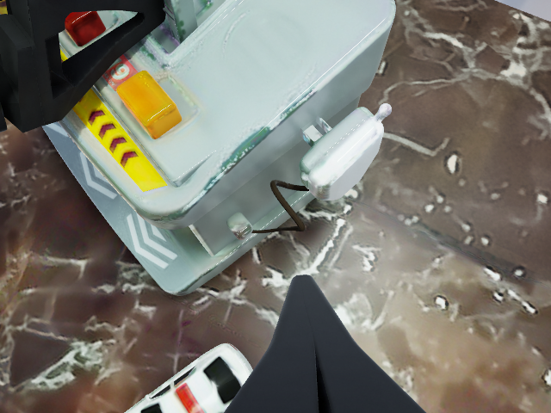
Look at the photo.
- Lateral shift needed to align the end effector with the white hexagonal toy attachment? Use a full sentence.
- Relative to the jaws, the side-to-side position of the white hexagonal toy attachment is 29 mm to the right.
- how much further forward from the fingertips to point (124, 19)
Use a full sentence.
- Depth-wise, along the approach, point (124, 19) lies in front of the fingers by 161 mm.
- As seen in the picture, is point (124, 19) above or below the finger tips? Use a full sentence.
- In the picture, point (124, 19) is above the finger tips.
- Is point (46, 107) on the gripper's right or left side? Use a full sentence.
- From the hand's current position, point (46, 107) is to the left.
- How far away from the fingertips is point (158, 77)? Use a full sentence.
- The gap between the jaw tips and point (158, 77) is about 149 mm.
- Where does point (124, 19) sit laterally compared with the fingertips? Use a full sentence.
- Measured left/right from the fingertips, point (124, 19) sits 85 mm to the left.
